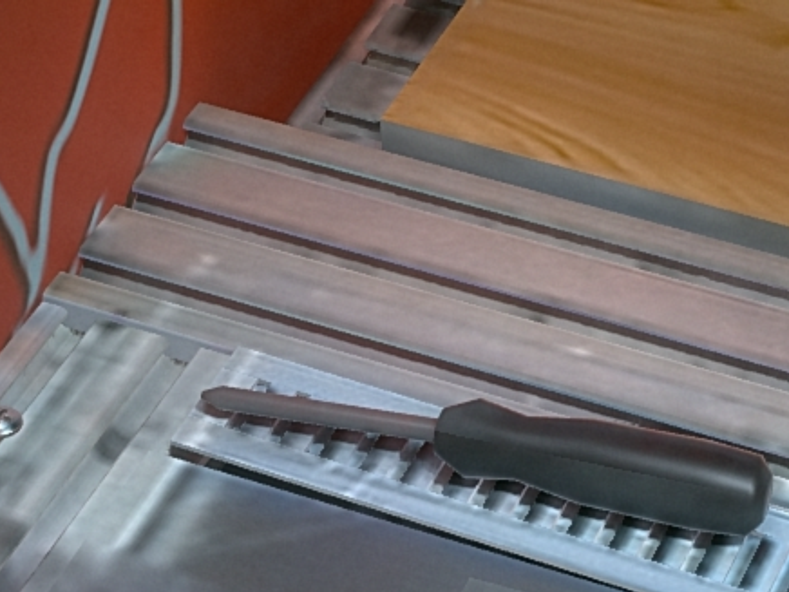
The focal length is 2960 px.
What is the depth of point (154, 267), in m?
0.78
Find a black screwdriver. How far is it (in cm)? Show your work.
Position in the image: (574, 462)
Edge pixels: (212, 387), (770, 499)
Span in pixels = sqrt((770 - 212)^2 + (499 - 387)^2) = 569 px
True span: about 14.4 cm
Distance from the camera = focal length * true span / span in pixels = 2960 * 14.4 / 569 = 74.9 cm
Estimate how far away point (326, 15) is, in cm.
90.6
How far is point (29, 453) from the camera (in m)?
0.74
